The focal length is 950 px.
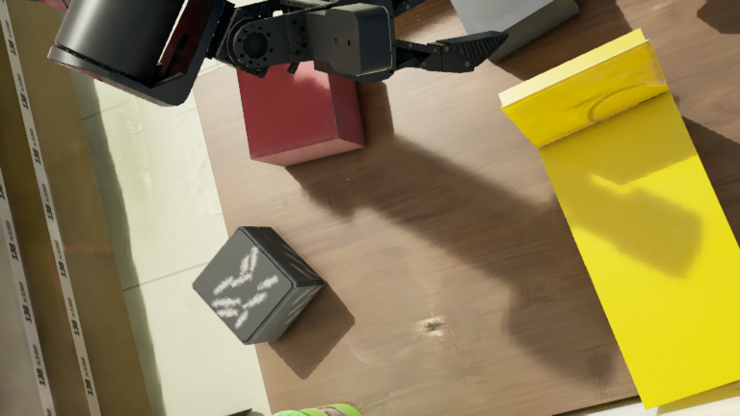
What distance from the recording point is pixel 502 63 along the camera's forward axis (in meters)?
1.07

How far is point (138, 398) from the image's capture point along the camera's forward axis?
6.586ft

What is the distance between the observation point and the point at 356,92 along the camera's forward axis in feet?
3.71

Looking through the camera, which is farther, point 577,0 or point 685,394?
point 577,0

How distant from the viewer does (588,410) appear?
106.0 cm

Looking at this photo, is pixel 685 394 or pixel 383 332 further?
pixel 383 332

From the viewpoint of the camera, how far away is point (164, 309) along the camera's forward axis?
2.10m

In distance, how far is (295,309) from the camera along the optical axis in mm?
1111

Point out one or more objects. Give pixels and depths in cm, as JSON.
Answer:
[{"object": "small black box", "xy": [271, 278], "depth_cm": 106.5}, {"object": "yellow box", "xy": [674, 324], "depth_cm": 87.2}]

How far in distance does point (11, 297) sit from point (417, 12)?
104.0cm

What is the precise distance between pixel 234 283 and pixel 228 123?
22.1 centimetres

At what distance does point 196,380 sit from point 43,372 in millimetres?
379

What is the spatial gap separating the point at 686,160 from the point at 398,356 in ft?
1.32

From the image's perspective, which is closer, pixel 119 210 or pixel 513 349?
pixel 513 349

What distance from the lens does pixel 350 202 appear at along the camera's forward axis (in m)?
1.12

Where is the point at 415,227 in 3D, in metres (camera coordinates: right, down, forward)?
(0.053, 0.023, 1.095)

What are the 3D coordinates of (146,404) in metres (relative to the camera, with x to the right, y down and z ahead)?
(-0.478, 0.422, 2.028)

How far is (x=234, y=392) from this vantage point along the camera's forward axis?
2.02 meters
